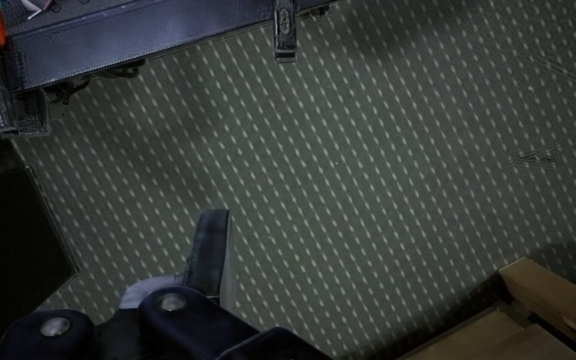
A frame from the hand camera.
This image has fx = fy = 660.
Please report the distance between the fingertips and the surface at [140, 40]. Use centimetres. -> It's 44.6 centimetres.
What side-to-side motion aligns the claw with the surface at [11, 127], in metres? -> About 0.247 metres left, I think.
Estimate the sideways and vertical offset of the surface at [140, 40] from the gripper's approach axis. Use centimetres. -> The gripper should go 14.9 centimetres left and 3.9 centimetres down.
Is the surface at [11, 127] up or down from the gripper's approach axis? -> In the gripper's frame, the vertical direction toward the surface at [11, 127] is down.
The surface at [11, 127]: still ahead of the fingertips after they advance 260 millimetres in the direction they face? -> Yes
